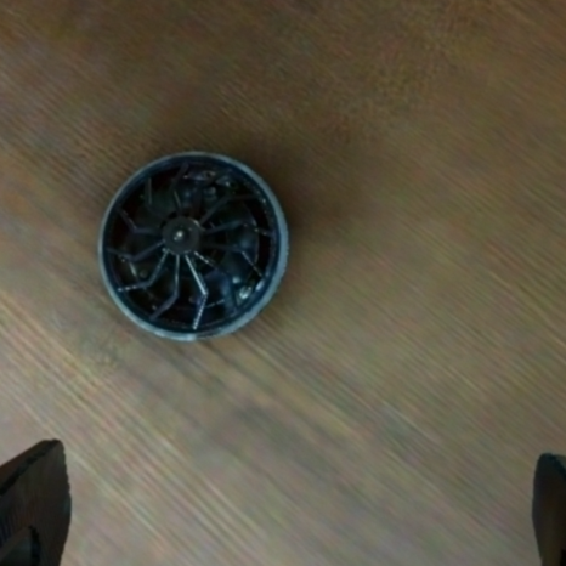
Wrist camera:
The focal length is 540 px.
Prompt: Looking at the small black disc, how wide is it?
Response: 51 mm.

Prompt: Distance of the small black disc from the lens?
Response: 135 mm.

